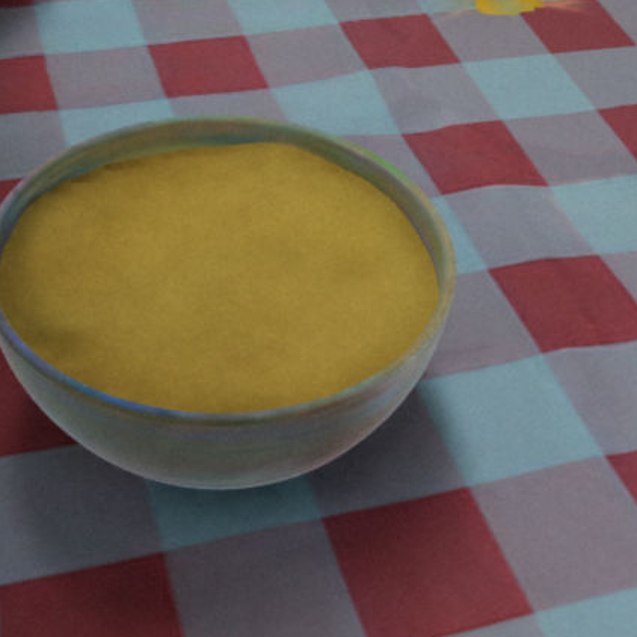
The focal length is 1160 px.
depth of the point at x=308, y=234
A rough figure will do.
~30 cm
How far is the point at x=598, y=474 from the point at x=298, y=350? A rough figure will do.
~9 cm
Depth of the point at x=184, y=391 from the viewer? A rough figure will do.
~26 cm
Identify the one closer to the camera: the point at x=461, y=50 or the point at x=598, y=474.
The point at x=598, y=474
